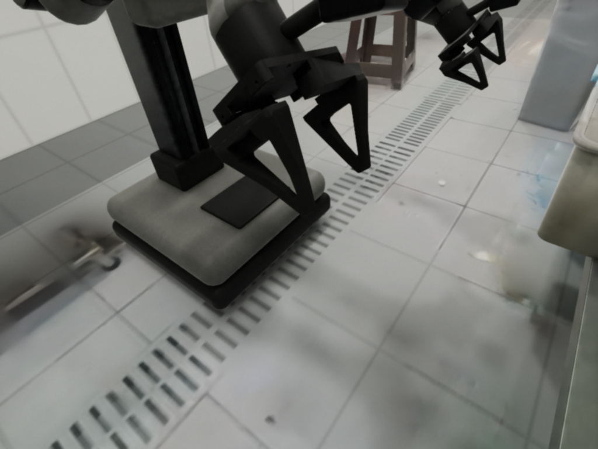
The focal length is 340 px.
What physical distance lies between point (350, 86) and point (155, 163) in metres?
0.82

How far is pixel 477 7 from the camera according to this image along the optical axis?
22.83 inches

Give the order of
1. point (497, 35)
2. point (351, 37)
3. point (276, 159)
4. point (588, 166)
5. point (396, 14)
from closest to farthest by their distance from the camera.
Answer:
1. point (588, 166)
2. point (497, 35)
3. point (276, 159)
4. point (396, 14)
5. point (351, 37)

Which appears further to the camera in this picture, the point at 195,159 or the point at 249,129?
the point at 195,159

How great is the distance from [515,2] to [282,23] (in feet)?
1.65

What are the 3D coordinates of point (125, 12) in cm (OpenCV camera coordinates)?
(-35.4, -43.3, 69.1)

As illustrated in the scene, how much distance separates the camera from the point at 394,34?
1.73 m

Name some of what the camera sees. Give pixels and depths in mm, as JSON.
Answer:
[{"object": "brown stool", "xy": [394, 71], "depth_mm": 1828}]

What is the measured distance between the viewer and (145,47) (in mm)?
733

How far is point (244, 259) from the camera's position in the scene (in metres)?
0.82

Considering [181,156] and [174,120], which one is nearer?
[174,120]

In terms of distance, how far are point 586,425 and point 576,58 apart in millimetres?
1390

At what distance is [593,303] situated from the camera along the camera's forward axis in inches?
21.73

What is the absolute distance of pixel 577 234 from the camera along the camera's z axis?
0.61 meters

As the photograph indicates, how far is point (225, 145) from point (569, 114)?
1675mm

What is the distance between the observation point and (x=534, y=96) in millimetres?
1438

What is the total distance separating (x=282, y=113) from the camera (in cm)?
21.0

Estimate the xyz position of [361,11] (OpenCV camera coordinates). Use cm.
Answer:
(3.5, -12.0, 19.1)
